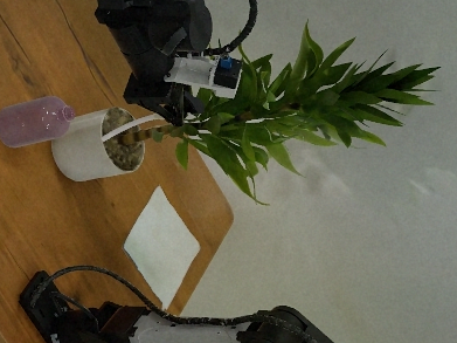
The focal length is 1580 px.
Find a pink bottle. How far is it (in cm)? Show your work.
Position in the image: (20, 125)
Opposite edges: (30, 100), (40, 141)
Apparent size = √((40 − 30)² + (141 − 100)²) = 42 px
True size ≈ 6.3 cm
Distance from the camera = focal length × true size / apparent size = 1580 × 6.3 / 42 = 237.0 cm
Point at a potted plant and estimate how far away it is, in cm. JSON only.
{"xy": [327, 114], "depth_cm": 224.3}
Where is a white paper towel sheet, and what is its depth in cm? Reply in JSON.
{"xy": [160, 248], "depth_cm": 268.1}
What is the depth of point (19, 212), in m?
2.419
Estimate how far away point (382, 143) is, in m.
2.302
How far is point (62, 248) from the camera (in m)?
2.485
